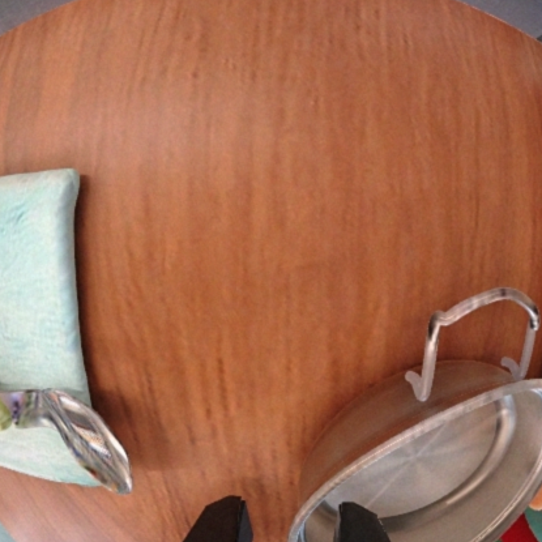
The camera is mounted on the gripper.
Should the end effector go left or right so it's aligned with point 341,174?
Right, judging by the image.
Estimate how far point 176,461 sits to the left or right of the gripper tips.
Probably 3.8 centimeters to the left.
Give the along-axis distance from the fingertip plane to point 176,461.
About 1.1 centimeters, forward only.
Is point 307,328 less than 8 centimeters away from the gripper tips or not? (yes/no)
yes
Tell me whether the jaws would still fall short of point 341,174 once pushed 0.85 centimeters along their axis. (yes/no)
yes
